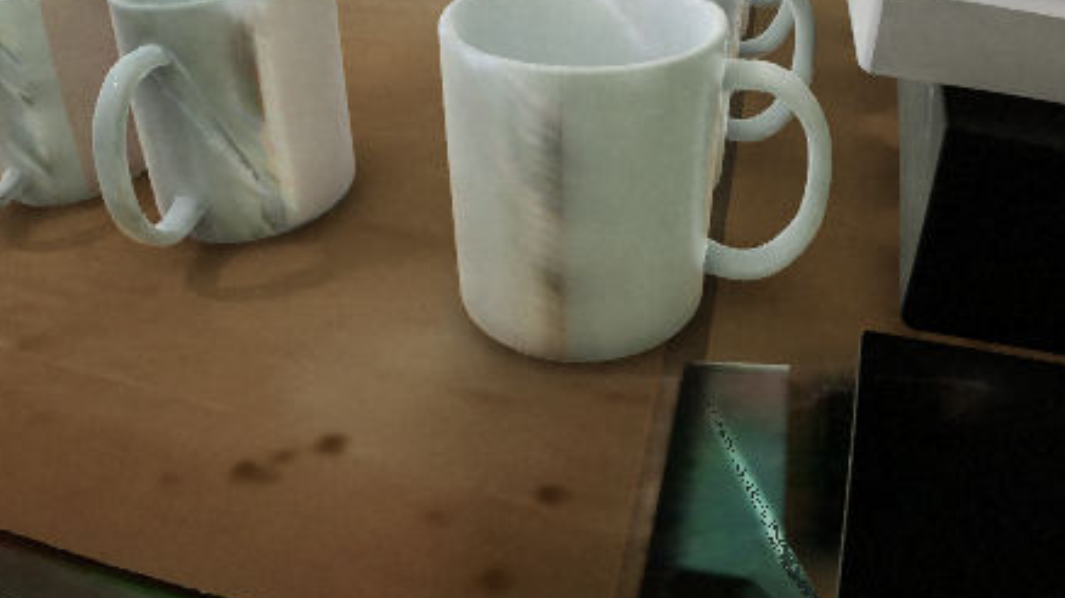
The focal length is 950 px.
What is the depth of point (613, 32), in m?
0.303
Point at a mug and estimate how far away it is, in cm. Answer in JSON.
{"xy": [565, 256], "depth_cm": 26.3}
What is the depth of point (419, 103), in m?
0.429
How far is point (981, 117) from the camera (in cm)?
27.0
